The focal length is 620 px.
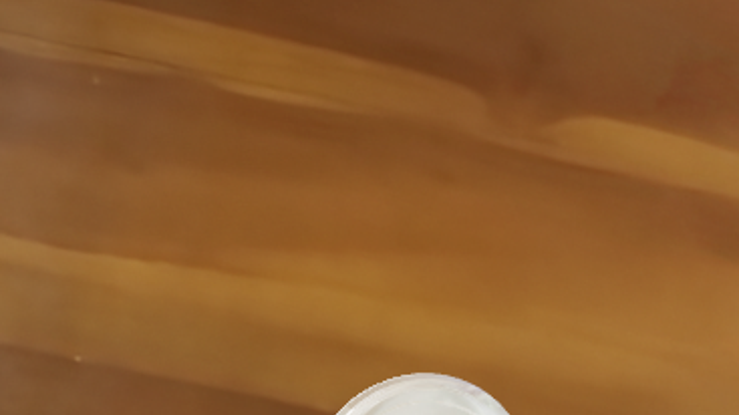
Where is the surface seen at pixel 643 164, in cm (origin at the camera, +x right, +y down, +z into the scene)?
(10.9, -1.7, 23.5)

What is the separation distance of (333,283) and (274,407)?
5.2 centimetres

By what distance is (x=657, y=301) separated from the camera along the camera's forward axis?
0.23 meters

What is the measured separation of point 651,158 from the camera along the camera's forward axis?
23.4 cm

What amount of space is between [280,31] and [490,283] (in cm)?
13.2

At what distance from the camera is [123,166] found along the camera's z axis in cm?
26.4

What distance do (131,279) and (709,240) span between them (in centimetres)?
22.8

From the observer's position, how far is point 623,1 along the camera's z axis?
9.42 inches

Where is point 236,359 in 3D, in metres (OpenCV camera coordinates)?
(-0.050, 0.059, 0.253)

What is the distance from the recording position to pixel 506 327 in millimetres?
239

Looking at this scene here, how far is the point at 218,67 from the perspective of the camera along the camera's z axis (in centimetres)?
26.1

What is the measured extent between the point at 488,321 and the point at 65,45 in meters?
0.20

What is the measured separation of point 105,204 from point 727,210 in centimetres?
24.7

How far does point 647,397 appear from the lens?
0.23 m

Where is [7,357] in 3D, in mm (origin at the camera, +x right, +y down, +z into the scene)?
(-138, 58, 265)

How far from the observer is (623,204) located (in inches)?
9.25

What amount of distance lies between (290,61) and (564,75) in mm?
111

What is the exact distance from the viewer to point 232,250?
256mm
